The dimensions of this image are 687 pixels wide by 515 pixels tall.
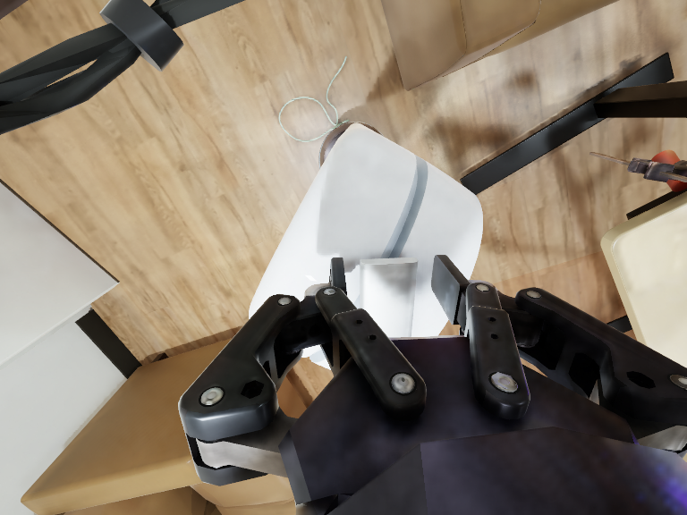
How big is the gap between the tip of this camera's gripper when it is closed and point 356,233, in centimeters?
2.9

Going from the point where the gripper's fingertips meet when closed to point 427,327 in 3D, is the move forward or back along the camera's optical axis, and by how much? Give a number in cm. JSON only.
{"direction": "forward", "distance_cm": 2.5}

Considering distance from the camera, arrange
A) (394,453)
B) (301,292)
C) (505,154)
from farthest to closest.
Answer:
(505,154) → (301,292) → (394,453)

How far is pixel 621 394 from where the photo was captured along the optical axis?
81 mm

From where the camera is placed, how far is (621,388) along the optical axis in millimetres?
80

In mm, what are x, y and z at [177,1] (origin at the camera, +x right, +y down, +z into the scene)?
(-45, -69, 82)

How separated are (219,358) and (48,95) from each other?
0.080m

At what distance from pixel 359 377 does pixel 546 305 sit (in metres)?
0.080

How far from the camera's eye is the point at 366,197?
188mm

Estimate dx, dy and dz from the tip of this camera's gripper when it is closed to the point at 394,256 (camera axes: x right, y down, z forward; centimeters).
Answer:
(0.7, -0.8, 1.7)

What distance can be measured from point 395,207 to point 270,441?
0.148m

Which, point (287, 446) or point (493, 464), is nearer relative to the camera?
point (493, 464)

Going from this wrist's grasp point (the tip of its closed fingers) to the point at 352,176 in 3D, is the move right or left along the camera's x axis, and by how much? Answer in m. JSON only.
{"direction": "left", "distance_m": 0.019}

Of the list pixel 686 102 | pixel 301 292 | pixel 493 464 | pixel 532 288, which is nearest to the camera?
pixel 493 464

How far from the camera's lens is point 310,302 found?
128 millimetres

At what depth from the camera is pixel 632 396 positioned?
0.078 metres

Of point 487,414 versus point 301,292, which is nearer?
point 487,414

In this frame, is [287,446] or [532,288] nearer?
[287,446]

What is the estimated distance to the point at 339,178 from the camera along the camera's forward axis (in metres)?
0.187

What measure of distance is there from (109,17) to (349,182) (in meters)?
0.128

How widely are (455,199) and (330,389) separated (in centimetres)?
17.4

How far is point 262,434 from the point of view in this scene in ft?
0.253

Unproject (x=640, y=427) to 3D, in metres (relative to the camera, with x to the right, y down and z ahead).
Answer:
(0.076, 0.043, 0.077)

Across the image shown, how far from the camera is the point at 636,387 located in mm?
79

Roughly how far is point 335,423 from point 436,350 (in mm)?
40

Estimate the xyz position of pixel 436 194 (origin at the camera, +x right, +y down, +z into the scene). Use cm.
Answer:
(6.3, -4.3, 20.7)

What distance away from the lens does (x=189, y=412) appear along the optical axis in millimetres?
73
